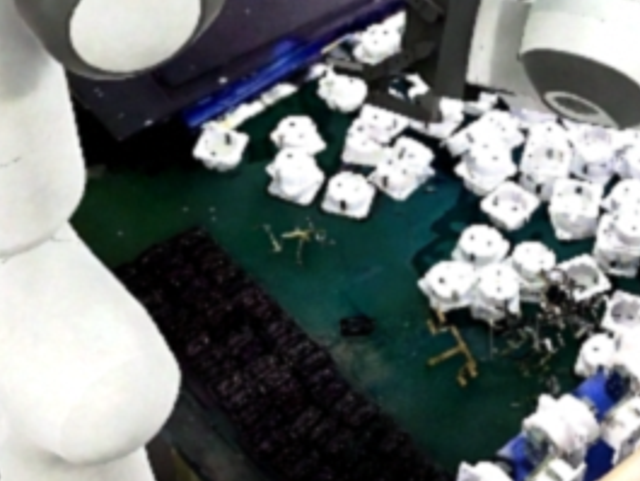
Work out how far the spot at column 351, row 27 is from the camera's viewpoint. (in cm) About 187 centimeters.
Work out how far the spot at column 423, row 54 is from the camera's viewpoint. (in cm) About 129 centimeters.
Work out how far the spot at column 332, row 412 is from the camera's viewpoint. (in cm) About 157 centimeters.
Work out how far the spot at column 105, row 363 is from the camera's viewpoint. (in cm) About 104 centimeters.
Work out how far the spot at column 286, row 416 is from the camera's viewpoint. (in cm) About 157 centimeters.
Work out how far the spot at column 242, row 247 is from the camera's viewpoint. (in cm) About 171 centimeters.
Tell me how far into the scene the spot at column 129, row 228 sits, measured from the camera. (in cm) Roughly 174 centimeters.
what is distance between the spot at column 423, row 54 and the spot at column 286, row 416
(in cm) Around 43 centimeters, point to point.
